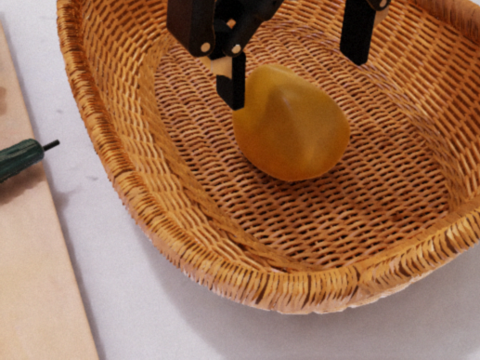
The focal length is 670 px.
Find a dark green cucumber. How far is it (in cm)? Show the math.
Location: (13, 164)
Edges: (18, 142), (31, 165)
Apparent size = √((31 − 18)² + (165 − 142)²) = 26 px
Actual size ≈ 1.5 cm
Distance from the camera = focal length × actual size / apparent size = 670 × 1.5 / 26 = 38.7 cm
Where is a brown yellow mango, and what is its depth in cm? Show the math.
Location: (288, 107)
Edges: (259, 169), (315, 85)
Apparent size = √((315 − 259)² + (169 − 85)²) = 101 px
Actual size ≈ 6.2 cm
Distance from the camera = focal length × actual size / apparent size = 670 × 6.2 / 101 = 41.1 cm
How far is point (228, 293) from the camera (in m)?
0.302
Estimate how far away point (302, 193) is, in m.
0.425
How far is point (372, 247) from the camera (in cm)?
39.5
